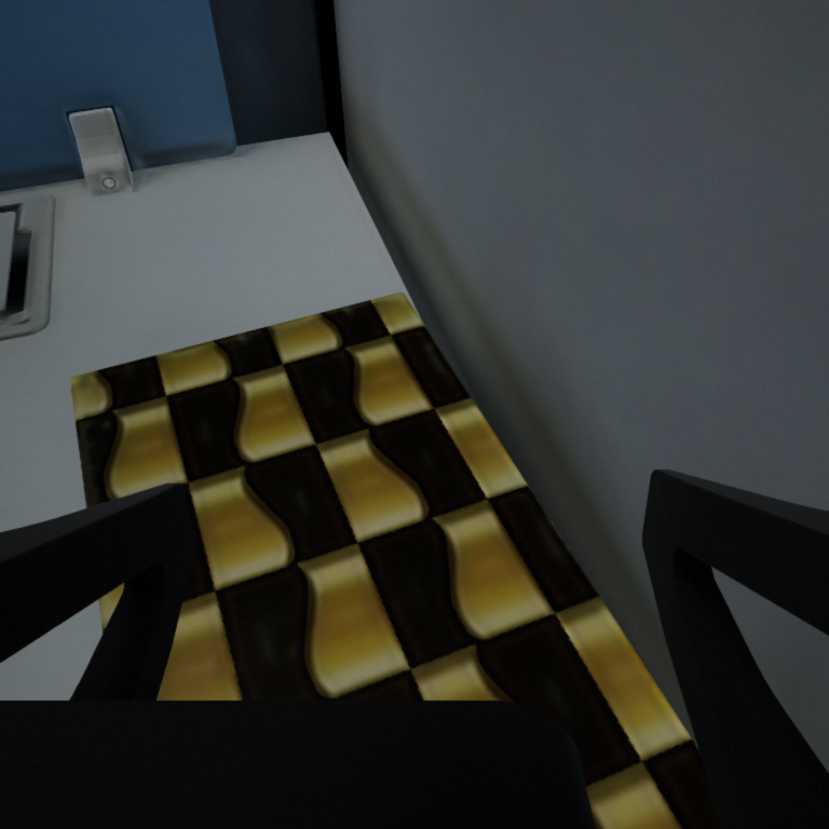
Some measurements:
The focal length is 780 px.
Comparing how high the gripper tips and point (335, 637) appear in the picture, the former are higher.
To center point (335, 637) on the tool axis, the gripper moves 2.5 cm left and 9.5 cm down.
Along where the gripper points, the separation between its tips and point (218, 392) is 18.2 cm.
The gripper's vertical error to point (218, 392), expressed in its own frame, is 5.6 cm down.
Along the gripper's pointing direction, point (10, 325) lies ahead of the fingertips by 30.8 cm.
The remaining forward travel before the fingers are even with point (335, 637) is 7.9 cm.
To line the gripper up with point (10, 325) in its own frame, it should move 22.8 cm left and 7.0 cm down.
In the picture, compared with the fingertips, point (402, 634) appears lower.
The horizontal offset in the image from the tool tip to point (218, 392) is 8.0 cm left.
